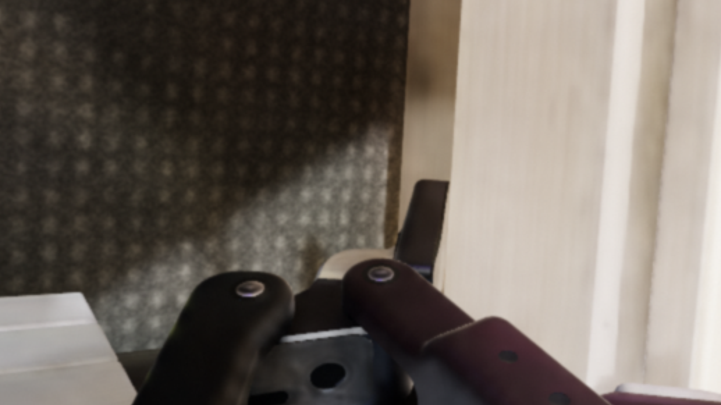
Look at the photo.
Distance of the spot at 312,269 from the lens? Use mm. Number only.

905

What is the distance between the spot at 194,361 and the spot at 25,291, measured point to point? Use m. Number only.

0.741

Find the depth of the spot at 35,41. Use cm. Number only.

73.6

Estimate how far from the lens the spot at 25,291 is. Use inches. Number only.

30.6

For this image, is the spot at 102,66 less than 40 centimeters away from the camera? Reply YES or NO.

NO.

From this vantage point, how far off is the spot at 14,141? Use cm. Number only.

74.7

